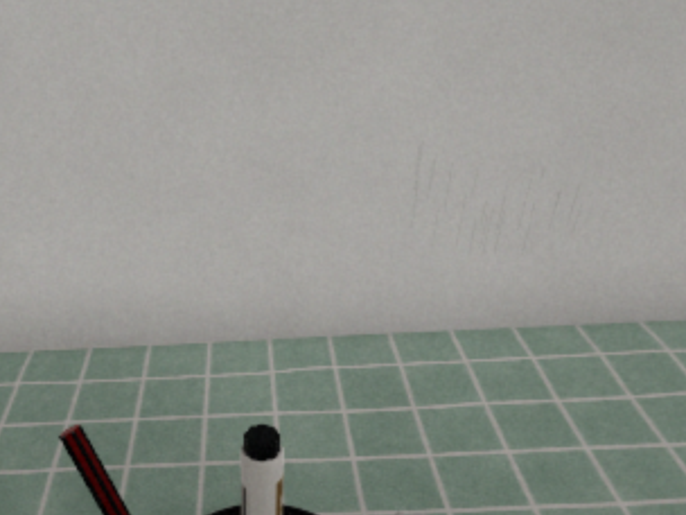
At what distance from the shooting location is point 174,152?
0.353 metres

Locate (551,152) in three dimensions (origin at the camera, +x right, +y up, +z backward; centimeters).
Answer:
(12.4, 6.3, -39.6)

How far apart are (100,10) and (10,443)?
273 mm

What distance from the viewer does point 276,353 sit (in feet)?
1.405

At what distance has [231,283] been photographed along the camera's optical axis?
0.410 metres

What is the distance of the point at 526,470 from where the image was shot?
354 millimetres

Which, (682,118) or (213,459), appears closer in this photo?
(213,459)

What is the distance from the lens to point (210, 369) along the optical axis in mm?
409

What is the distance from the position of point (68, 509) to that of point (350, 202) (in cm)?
26.0

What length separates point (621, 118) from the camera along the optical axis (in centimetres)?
39.2

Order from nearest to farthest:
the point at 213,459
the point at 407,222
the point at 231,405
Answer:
the point at 213,459
the point at 231,405
the point at 407,222

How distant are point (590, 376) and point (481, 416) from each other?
0.293ft

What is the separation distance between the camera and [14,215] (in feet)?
1.164

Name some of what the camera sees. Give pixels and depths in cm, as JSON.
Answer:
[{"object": "white marker", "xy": [262, 439], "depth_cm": 18.5}]

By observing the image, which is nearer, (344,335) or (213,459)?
(213,459)

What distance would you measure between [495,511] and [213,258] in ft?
0.768

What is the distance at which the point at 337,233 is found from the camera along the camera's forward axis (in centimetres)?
40.2

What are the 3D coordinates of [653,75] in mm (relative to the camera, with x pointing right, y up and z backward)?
(172, 102, -380)
